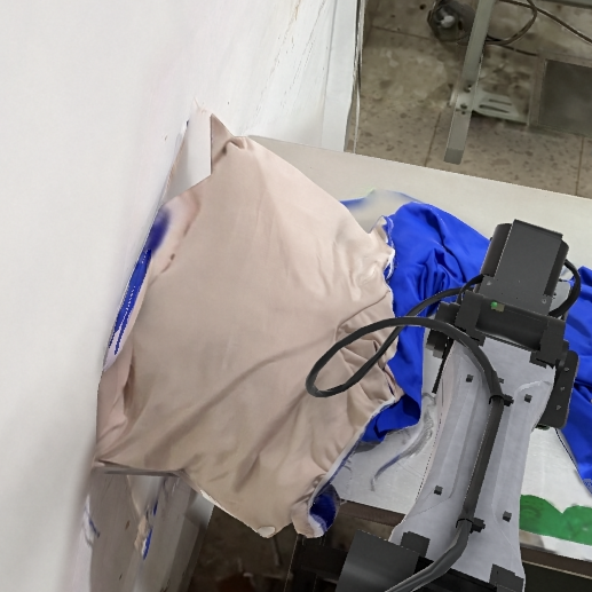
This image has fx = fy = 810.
**Is the distance from the camera to pixel [440, 408] greater than the distance to pixel [536, 299]?**
no

**Determine whether pixel [535, 285] or pixel [135, 362] is closer to the camera.**
pixel [535, 285]

**Estimate the distance from the camera to pixel [428, 487]. Answer in cm. Leave out the unit.**
40.3

**For the log: distance between pixel [135, 362] and pixel [297, 450] (cm)? Leave out the unit.**
17.8

